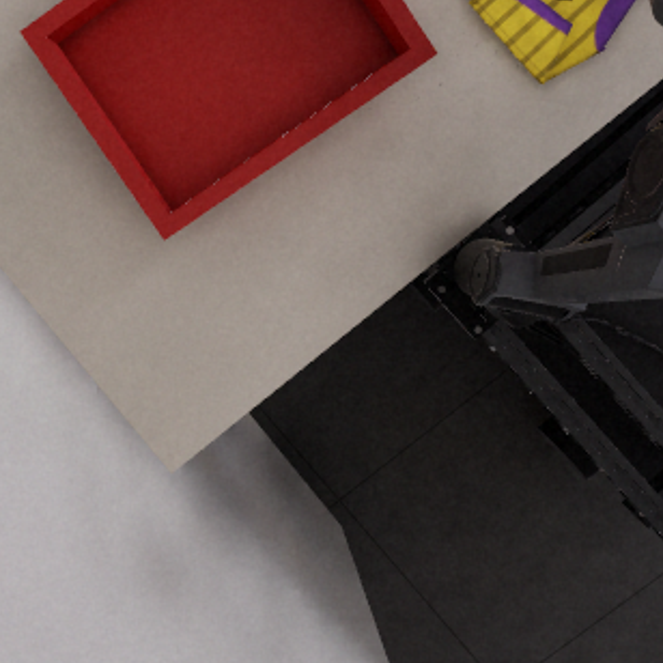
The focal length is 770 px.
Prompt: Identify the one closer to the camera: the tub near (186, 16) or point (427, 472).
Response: The tub near (186, 16).

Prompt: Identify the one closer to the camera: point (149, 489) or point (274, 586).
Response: Point (149, 489).

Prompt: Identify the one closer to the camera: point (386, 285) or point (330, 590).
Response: Point (386, 285).

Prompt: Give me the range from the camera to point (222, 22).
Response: About 87.5 cm.

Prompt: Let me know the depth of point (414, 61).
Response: About 86.2 cm.

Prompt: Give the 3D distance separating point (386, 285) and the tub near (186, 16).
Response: About 40.8 cm.

